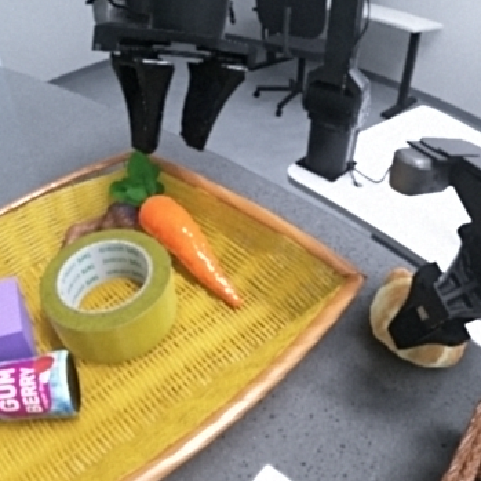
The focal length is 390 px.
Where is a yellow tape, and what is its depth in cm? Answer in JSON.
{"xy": [80, 336], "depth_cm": 27.4}
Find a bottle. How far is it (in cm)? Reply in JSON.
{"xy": [37, 385], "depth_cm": 24.0}
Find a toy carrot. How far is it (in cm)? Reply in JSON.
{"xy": [141, 186], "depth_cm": 38.6}
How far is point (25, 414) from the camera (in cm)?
24.5
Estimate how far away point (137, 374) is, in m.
0.300
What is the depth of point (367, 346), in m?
0.308
